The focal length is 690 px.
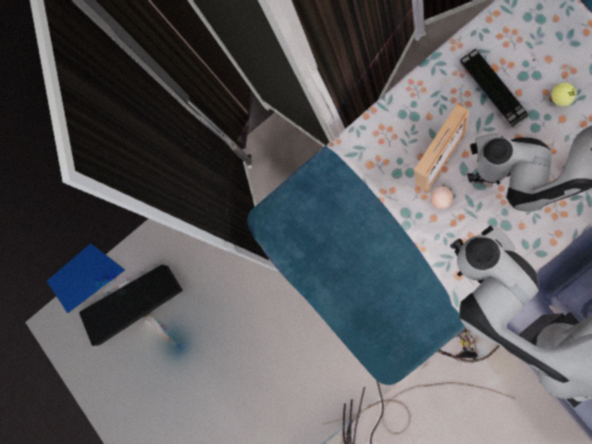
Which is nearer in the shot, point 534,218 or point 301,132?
point 534,218

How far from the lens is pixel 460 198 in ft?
6.831

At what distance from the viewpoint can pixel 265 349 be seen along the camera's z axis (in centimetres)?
287.8

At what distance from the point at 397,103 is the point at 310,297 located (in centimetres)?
66.6

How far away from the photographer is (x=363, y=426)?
2754 mm

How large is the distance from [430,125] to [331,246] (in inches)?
19.07

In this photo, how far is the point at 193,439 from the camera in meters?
2.883

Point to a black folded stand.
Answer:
(495, 83)

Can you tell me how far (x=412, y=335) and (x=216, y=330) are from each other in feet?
3.672

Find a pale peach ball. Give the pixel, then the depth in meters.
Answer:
[441, 193], 2.035 meters

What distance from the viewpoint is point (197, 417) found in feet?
9.494

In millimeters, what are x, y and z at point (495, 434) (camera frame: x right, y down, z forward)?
(768, 818, 2653)

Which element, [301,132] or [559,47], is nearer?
[559,47]

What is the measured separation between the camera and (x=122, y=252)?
10.068ft

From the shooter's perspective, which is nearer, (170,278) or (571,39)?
(571,39)

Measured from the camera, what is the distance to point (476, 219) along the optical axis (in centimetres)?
206.3

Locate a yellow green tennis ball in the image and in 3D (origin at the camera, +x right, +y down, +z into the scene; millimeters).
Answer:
(564, 96), at (781, -365, 2003)

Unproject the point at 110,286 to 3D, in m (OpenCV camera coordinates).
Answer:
(-0.823, 0.285, 3.057)

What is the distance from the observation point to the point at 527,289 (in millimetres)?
1415

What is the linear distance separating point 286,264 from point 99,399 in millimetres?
1332
